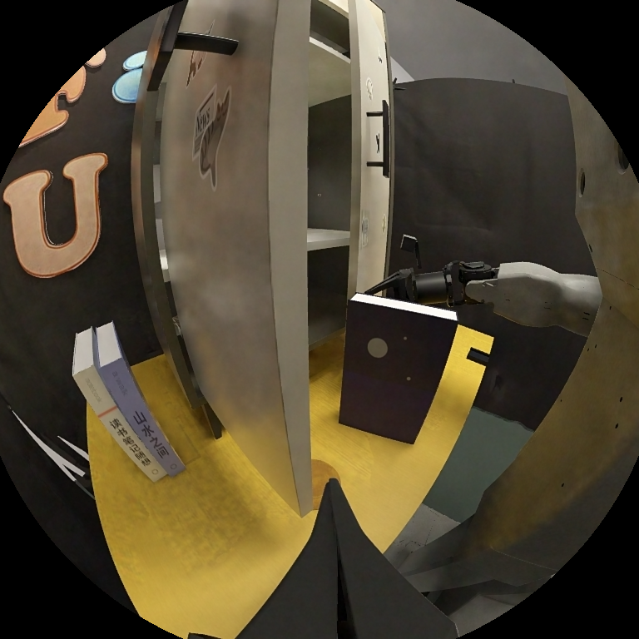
Taking depth into account, the point at (582, 292) and the point at (187, 129) are 50.8cm apart.
Relative to the camera, the point at (210, 96) sits at a depth of 7.6cm.
Of the blue-purple book at (135, 415) and the point at (349, 406), the shallower in depth is the blue-purple book at (135, 415).
The distance from the camera to the point at (394, 530) is 24.7cm.
Looking at the point at (187, 129) and the point at (582, 292), the camera sits closer to the point at (187, 129).
In the comparison between the point at (502, 421) and the point at (294, 499), the closer to the camera is the point at (294, 499).
The straight-line distance between the point at (210, 96) and the blue-purple book at (135, 415) is 36.2cm.
